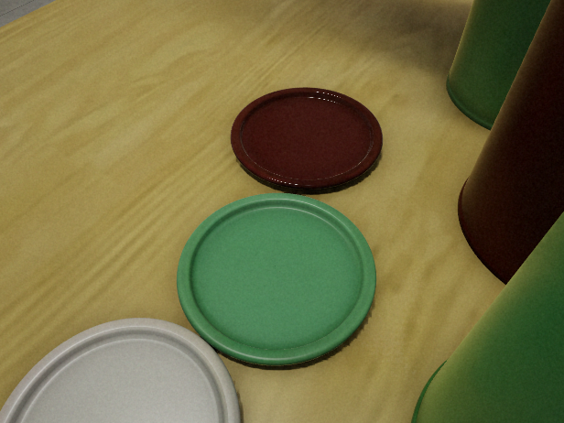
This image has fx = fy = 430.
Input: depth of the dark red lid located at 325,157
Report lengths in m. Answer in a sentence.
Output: In this image, the depth of the dark red lid located at 325,157 is roughly 0.241 m.
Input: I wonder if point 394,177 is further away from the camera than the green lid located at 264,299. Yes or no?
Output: yes
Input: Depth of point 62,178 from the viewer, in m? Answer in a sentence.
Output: The range from the camera to point 62,178 is 0.236 m.
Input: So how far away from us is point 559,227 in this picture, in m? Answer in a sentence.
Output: The range from the camera to point 559,227 is 0.081 m.
